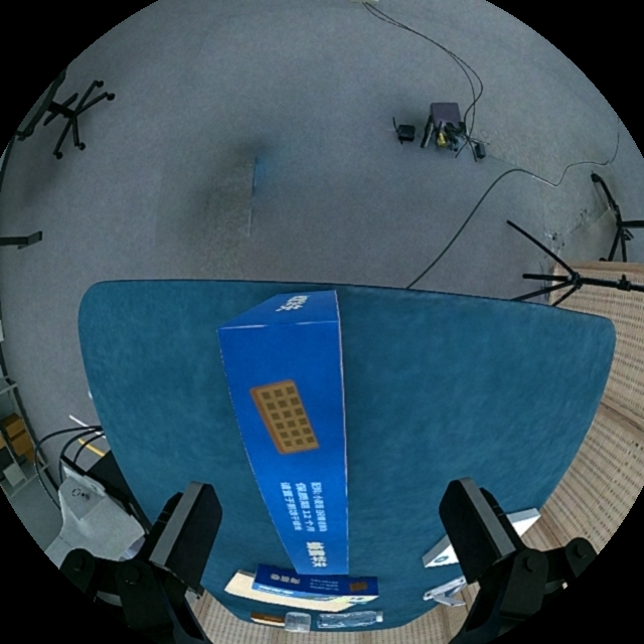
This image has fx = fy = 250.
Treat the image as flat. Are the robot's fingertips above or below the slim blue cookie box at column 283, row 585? Above
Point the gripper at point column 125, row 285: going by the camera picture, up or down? Up
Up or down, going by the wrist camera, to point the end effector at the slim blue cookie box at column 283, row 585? Down
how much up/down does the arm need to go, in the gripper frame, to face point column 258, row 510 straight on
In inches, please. Down by 7.3 inches
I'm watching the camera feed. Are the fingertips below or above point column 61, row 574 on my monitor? Above
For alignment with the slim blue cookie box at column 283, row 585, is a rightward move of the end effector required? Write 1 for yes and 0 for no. 0
